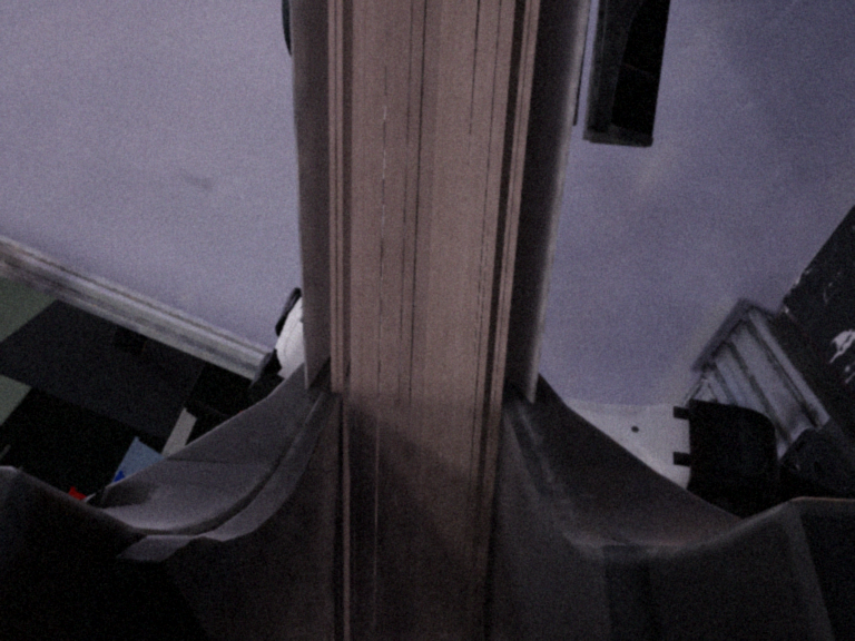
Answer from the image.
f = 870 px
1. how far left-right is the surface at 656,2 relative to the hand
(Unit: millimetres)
74 millimeters right.
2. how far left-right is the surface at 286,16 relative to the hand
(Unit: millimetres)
70 millimeters left.
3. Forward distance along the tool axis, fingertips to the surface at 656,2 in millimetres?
181 millimeters.
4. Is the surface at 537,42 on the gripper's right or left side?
Right.
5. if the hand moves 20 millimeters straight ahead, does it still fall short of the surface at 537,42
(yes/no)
No.
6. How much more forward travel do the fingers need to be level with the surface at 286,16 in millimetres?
255 millimeters.
